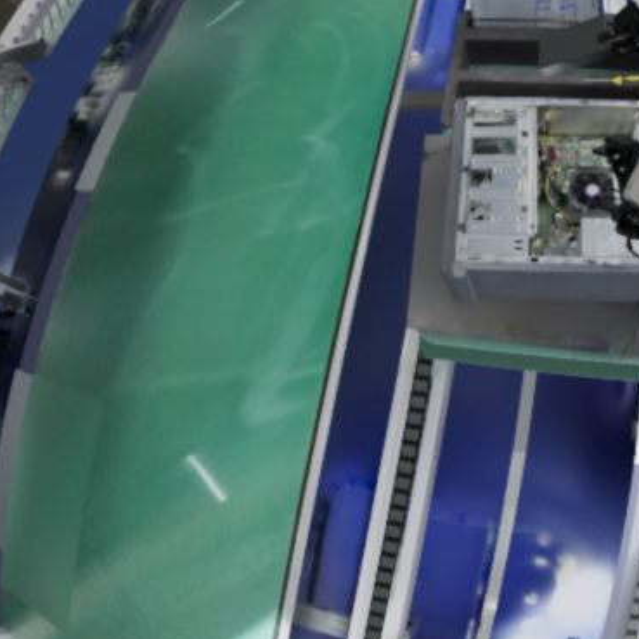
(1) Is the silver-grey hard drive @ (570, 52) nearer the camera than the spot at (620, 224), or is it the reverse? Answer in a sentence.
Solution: In the depth comparison of the silver-grey hard drive @ (570, 52) and the spot at (620, 224), the closer one is the spot at (620, 224).
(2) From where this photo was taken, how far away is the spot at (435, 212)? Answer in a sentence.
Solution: As far as I can tell, the spot at (435, 212) is 105.2 centimetres from the camera.
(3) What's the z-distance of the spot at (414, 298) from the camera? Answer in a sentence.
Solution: The camera sees the spot at (414, 298) at a depth of 102.2 centimetres.
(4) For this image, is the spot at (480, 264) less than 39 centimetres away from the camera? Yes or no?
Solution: no
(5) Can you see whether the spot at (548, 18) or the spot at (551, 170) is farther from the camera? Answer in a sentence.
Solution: Measured from the camera, the farther of the spot at (548, 18) and the spot at (551, 170) is the spot at (548, 18).
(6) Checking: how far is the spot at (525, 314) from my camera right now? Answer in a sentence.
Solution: Looking through the camera, the spot at (525, 314) is about 93.0 centimetres away.
